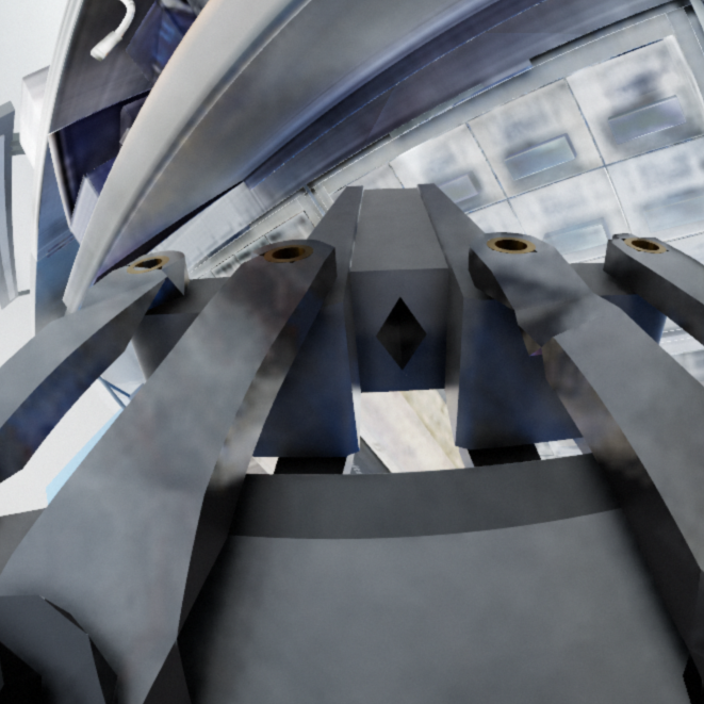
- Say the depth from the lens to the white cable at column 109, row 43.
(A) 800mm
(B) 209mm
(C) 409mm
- (B) 209mm
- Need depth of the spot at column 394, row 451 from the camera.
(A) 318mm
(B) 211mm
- (A) 318mm
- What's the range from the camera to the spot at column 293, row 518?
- 26mm
